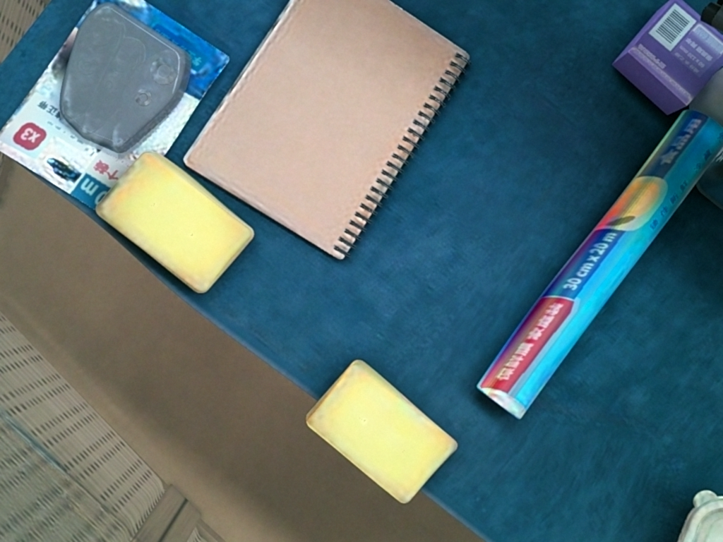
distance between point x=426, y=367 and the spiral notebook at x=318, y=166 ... 19.6 cm
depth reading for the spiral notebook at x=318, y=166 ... 81.0 cm
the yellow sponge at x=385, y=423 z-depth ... 79.1 cm
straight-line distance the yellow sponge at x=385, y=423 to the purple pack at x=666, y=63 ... 37.8 cm
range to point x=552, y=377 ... 82.5 cm
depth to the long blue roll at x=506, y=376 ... 78.4 cm
